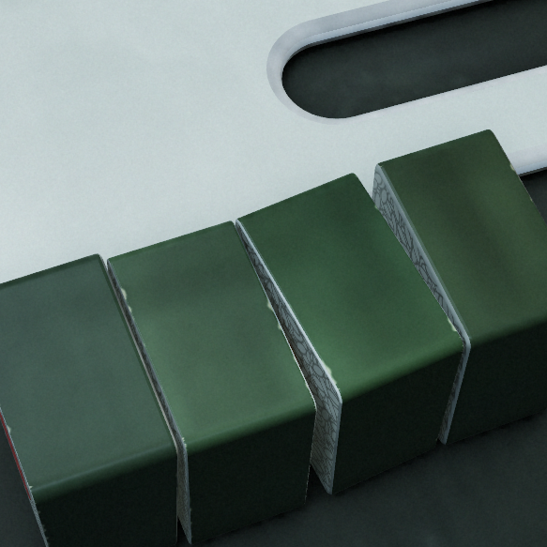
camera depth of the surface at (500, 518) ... 10.6 inches
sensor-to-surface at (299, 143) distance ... 11.9 inches
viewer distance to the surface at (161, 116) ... 12.0 inches
